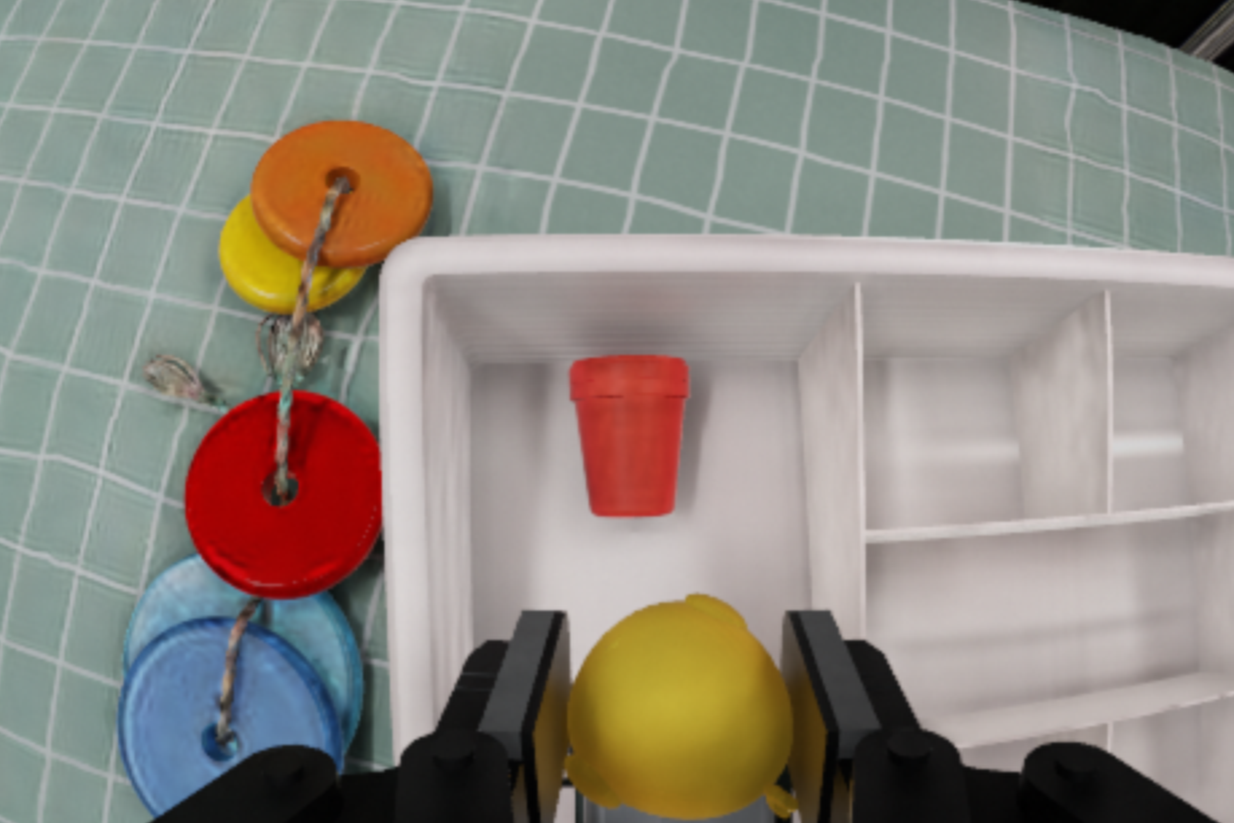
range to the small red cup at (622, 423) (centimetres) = 18
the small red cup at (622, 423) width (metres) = 0.02
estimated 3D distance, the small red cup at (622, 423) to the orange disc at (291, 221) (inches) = 10
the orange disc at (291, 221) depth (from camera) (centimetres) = 36
